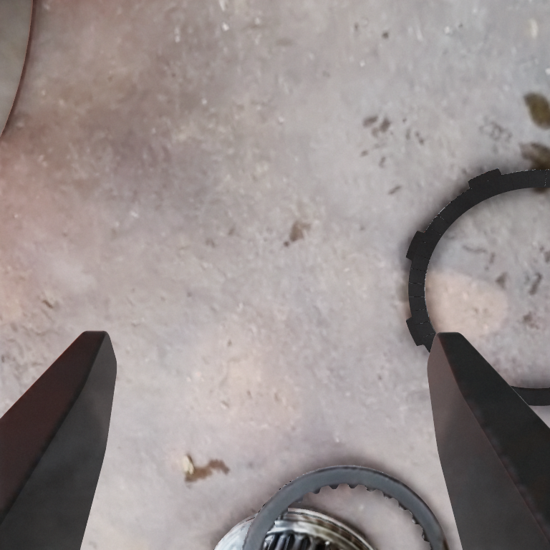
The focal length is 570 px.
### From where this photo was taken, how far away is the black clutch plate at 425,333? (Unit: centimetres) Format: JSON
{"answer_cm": 29.2}

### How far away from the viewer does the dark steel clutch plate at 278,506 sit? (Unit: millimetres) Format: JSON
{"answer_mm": 304}

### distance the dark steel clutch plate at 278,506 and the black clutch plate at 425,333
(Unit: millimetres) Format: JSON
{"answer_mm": 120}

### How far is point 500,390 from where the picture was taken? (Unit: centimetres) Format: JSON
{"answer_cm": 8.6}

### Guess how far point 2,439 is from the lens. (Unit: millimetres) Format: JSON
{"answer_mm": 78}

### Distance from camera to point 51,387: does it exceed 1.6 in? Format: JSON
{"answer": true}

